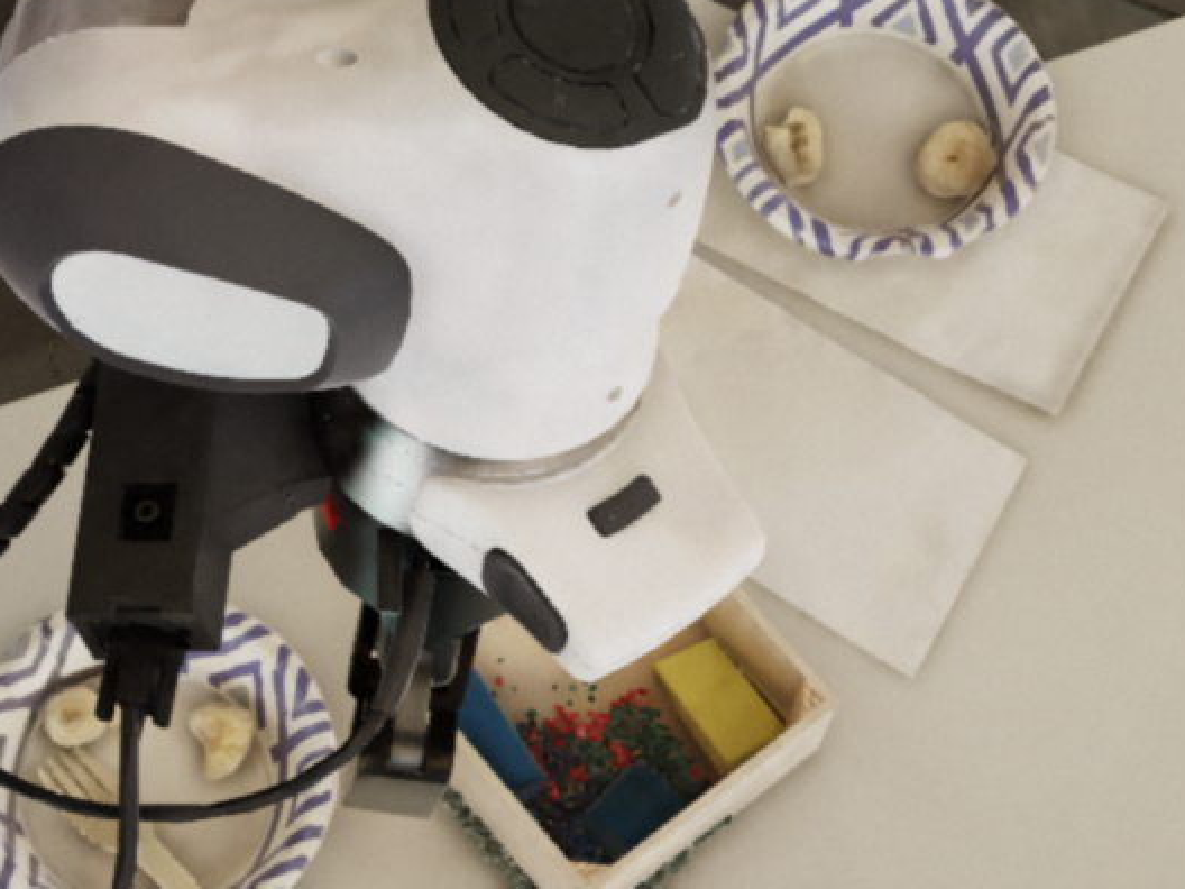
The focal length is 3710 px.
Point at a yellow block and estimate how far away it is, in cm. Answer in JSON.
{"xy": [732, 730], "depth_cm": 150.7}
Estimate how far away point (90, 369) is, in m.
1.017
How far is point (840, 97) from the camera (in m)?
1.660
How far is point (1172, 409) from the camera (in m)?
1.614
